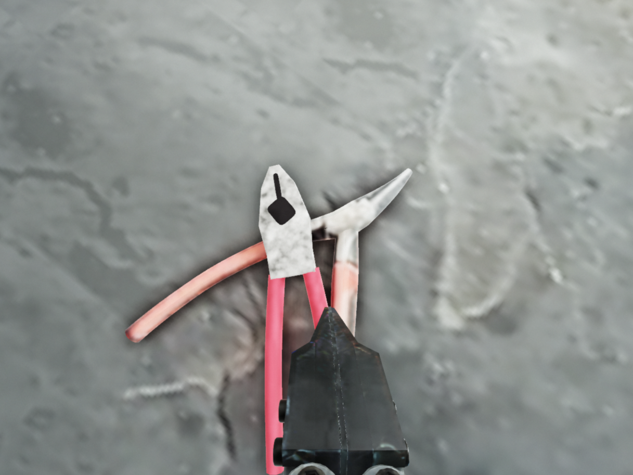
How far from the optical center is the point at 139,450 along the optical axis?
0.17 m

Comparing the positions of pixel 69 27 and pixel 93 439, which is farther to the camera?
pixel 69 27

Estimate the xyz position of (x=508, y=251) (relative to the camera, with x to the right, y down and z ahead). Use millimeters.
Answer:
(125, 9, 191)

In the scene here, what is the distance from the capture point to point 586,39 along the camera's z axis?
0.694 ft

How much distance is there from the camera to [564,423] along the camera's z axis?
0.583ft

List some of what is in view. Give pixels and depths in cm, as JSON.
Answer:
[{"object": "pliers", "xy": [289, 242], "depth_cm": 16.6}]

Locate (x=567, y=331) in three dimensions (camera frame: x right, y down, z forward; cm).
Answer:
(15.9, 5.9, 18.5)

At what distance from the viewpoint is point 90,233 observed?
191 mm

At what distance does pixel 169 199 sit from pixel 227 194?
38 mm

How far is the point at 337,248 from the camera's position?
0.18 metres

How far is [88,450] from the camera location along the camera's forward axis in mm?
174

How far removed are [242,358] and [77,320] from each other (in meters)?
0.11

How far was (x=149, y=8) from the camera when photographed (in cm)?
21.3

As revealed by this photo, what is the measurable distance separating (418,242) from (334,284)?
0.209ft

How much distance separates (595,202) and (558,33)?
0.12 m

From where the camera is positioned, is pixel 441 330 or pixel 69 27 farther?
pixel 69 27

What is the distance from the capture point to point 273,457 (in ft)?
0.20
